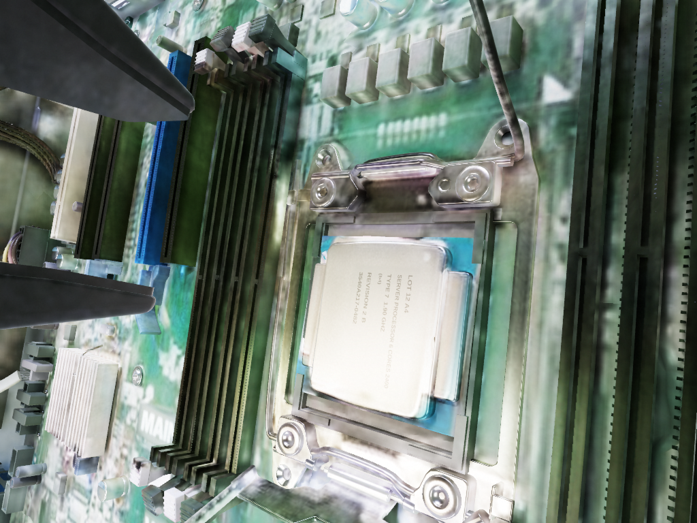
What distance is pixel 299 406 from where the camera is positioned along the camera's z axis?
13.9cm

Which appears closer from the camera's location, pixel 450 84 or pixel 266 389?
pixel 450 84

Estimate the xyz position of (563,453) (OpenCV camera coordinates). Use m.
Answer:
(0.041, 0.037, 0.094)

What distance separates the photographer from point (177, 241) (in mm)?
183

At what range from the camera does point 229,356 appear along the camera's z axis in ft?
0.52

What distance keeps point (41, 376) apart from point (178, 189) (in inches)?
5.99

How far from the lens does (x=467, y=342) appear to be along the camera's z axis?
0.11m

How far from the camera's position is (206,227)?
0.18 m

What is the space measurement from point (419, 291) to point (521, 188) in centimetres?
3.3

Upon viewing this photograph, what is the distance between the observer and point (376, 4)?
0.15 metres

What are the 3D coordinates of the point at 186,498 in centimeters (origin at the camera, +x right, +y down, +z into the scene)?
(-4.9, 7.1, 14.8)

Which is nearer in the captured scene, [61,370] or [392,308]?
[392,308]

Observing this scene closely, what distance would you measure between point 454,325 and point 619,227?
0.128ft

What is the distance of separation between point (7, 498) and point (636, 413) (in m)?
0.30

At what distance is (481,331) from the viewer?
11.0 centimetres

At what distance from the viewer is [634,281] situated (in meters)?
0.09

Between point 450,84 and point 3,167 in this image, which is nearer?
point 450,84
